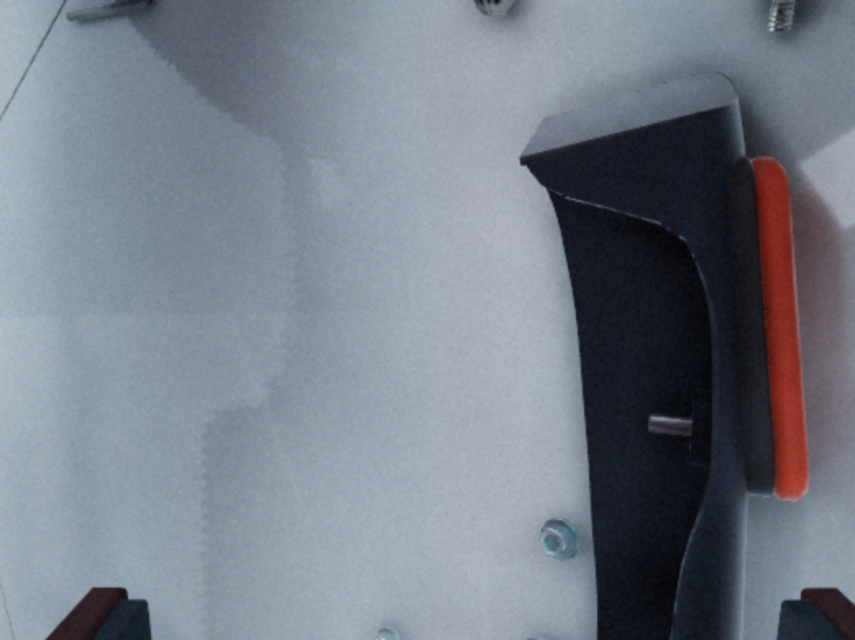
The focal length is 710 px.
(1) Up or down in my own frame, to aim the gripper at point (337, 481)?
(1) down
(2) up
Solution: (1) down
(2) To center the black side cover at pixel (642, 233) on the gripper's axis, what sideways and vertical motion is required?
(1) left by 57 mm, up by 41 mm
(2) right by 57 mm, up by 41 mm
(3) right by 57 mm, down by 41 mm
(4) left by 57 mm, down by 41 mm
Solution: (2) right by 57 mm, up by 41 mm
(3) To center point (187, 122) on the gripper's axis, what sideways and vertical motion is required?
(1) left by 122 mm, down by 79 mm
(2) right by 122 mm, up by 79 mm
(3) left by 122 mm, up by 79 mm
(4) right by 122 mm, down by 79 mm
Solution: (3) left by 122 mm, up by 79 mm
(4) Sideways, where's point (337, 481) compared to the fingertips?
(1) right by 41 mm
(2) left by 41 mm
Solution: (2) left by 41 mm
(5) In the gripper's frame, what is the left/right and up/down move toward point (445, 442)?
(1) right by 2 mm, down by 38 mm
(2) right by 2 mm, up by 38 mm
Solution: (1) right by 2 mm, down by 38 mm
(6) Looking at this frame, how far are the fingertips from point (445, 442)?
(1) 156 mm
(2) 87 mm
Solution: (1) 156 mm
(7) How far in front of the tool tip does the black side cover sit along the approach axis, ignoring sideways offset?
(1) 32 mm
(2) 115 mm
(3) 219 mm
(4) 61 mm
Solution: (2) 115 mm
